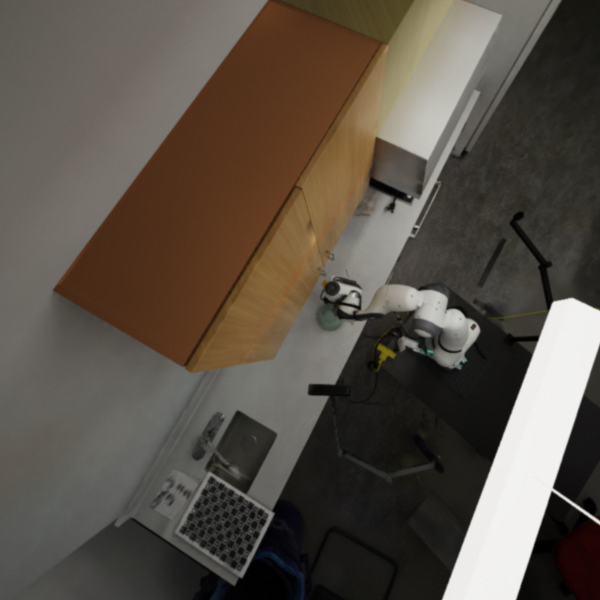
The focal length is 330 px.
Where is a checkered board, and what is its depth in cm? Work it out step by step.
Location: (219, 521)
Edges: (191, 502), (258, 545)
Size in pixels = sqrt((258 - 191)**2 + (545 - 502)**2) = 80 px
Real size ~ 39.7 cm
Depth = focal length * real size / size in pixels = 330 * 39.7 / 80 = 163.8 cm
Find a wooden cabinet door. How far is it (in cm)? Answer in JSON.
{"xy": [337, 162], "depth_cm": 91.1}
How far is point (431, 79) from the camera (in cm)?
129.1
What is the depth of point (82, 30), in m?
0.528
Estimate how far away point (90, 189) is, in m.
0.667
